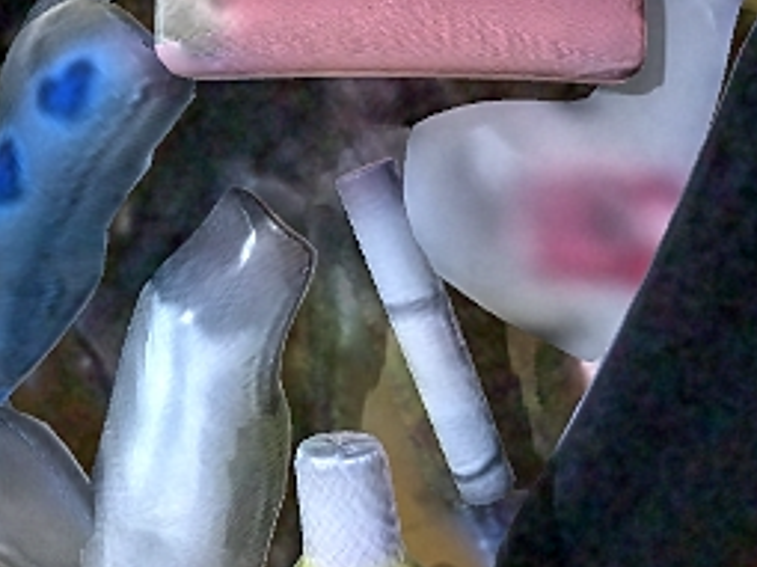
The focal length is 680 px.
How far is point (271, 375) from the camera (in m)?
0.14
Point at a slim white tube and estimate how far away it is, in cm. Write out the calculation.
Location: (399, 250)
Edge pixels: (401, 344), (456, 323)
Span in pixels = sqrt((456 - 401)**2 + (344 - 323)**2) = 59 px
Actual span ~ 1.3 cm
Depth = focal length * actual span / span in pixels = 680 * 1.3 / 59 = 15.0 cm
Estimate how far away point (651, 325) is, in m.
0.09
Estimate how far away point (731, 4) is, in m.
0.12
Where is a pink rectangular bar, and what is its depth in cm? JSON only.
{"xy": [494, 4], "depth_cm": 11.5}
